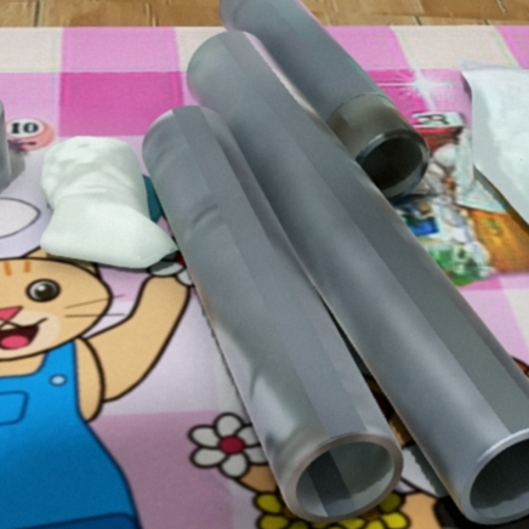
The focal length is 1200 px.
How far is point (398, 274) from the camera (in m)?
0.279
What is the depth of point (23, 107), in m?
0.387
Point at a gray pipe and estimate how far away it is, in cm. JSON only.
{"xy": [203, 193], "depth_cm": 30.7}
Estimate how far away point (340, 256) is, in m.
0.291
